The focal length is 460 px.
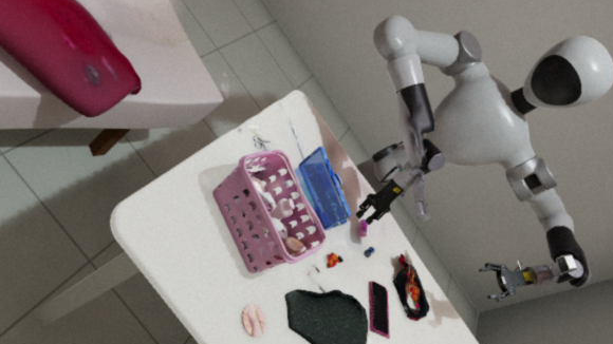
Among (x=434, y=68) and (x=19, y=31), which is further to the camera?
(x=434, y=68)

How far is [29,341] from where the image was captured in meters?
1.33

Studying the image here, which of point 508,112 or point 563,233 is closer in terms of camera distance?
point 508,112

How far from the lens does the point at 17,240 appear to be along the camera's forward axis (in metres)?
1.43

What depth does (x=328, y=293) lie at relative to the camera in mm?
1151

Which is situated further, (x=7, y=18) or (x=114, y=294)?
(x=114, y=294)

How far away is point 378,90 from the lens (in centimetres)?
315.7

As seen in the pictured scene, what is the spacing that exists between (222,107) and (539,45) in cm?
182.2

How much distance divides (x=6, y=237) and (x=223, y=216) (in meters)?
0.82

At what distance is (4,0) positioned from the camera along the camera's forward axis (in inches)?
42.36

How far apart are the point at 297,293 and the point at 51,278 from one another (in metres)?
0.86

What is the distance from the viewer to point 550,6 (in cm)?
256.3

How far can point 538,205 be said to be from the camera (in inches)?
59.14

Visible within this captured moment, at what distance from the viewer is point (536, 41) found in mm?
2659

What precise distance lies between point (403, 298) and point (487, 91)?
2.218 ft

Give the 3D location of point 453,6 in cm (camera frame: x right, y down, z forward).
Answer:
(86.9, -97.6, 275.5)

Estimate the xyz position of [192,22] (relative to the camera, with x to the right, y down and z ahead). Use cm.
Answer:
(-62.8, -82.5, 254.3)
